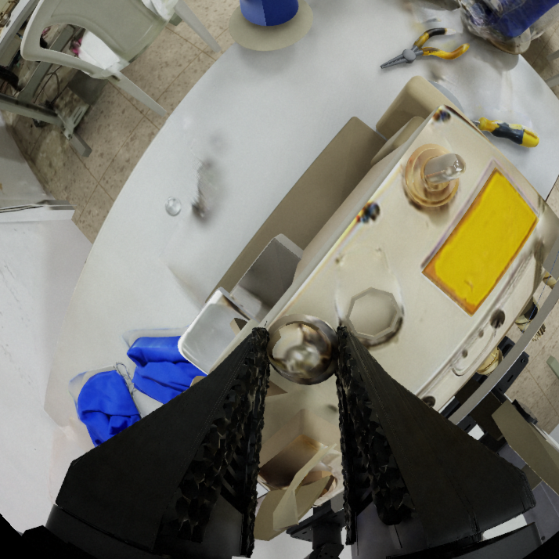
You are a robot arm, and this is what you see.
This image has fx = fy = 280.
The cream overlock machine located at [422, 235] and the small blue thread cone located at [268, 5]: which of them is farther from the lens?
small blue thread cone

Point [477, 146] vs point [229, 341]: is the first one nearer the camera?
Yes.

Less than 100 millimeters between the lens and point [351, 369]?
Yes.

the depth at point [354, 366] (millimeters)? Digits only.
67

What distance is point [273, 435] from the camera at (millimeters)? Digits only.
130

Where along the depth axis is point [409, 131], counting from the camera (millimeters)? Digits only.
186

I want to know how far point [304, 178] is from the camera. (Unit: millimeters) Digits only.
302

